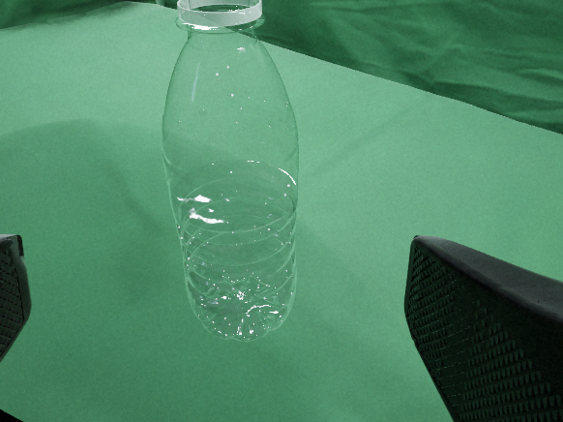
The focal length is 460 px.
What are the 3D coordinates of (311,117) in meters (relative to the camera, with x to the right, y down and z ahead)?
(0.029, -0.093, 0.457)

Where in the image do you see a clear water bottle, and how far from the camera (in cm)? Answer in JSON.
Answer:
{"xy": [215, 208], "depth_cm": 18.5}

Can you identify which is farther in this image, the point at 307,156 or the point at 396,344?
the point at 307,156

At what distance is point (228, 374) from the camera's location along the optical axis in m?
0.232

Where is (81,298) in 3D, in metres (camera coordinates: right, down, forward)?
(-0.119, 0.052, 0.272)

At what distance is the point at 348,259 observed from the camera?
29.7cm

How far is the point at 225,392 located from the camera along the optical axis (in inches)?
8.84

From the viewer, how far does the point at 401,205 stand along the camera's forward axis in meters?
0.343

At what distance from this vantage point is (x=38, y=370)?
0.234 m

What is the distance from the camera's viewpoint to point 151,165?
1.271 feet

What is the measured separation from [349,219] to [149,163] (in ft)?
0.586

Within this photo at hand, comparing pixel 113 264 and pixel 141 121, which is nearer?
pixel 113 264

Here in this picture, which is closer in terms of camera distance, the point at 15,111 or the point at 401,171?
the point at 401,171

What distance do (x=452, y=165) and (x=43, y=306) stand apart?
32.1 centimetres

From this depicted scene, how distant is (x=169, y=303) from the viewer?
26.9 cm

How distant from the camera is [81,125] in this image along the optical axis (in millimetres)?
446

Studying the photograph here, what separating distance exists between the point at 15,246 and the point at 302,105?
15.76 inches

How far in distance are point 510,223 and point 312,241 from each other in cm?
14.1
